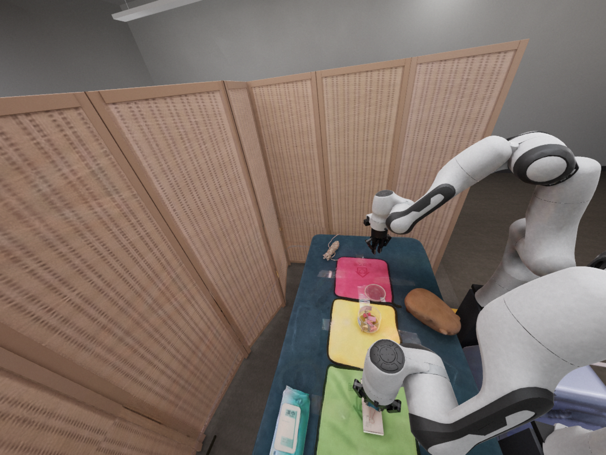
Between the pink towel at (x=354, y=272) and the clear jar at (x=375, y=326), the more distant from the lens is the pink towel.
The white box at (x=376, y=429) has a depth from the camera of 60.1 centimeters.
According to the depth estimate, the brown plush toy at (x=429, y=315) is 79.6 centimeters from the camera.
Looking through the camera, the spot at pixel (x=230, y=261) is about 118.5 centimeters away.
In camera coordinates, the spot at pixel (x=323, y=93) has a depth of 126.7 centimeters.
